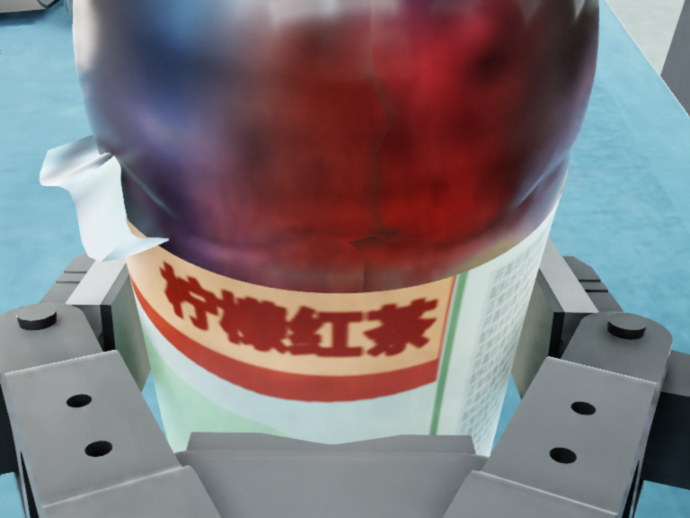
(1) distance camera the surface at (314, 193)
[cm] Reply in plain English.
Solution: The camera's distance to the surface at (314, 193) comes out to 8.4 centimetres.
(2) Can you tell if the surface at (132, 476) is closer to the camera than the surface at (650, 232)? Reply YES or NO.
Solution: YES
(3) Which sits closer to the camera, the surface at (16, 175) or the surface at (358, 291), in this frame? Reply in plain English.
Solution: Checking the surface at (16, 175) against the surface at (358, 291), the one with less depth is the surface at (358, 291).
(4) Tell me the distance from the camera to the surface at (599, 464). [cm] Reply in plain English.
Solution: In camera coordinates, the surface at (599, 464) has a depth of 7.5 centimetres.
